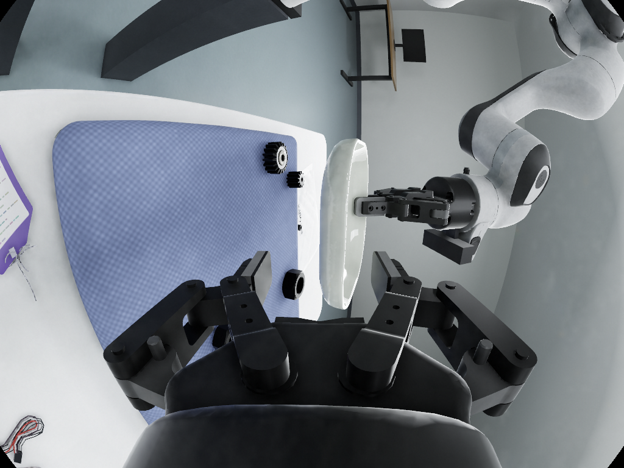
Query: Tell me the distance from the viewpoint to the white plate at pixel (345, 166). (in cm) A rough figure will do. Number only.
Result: 17
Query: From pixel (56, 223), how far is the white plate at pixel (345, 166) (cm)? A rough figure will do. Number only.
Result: 24
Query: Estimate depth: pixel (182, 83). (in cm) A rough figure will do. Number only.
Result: 95
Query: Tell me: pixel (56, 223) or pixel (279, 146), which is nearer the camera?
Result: pixel (56, 223)
